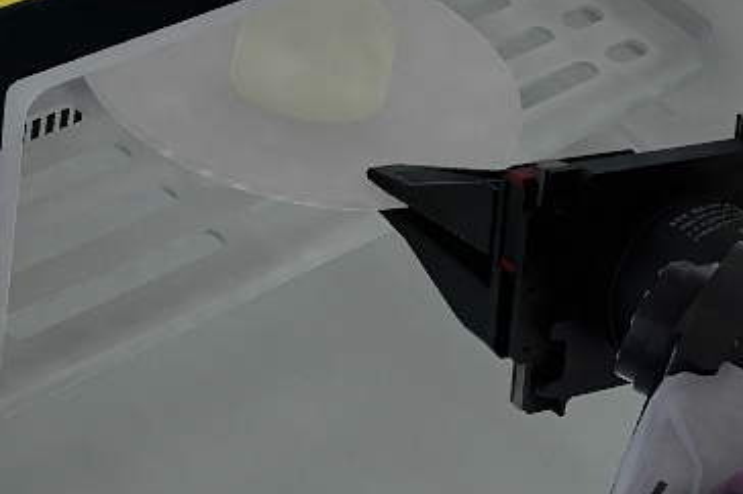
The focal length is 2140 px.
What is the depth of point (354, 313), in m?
1.060
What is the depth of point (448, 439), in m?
1.013
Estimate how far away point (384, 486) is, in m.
0.981
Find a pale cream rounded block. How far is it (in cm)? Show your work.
Location: (331, 74)
Edges: (238, 31), (391, 65)
Apparent size = √((391 - 238)² + (65 - 31)²) = 157 px
Real size ≈ 5.3 cm
Distance = focal length · real size / apparent size = 2140 · 5.3 / 157 = 72.2 cm
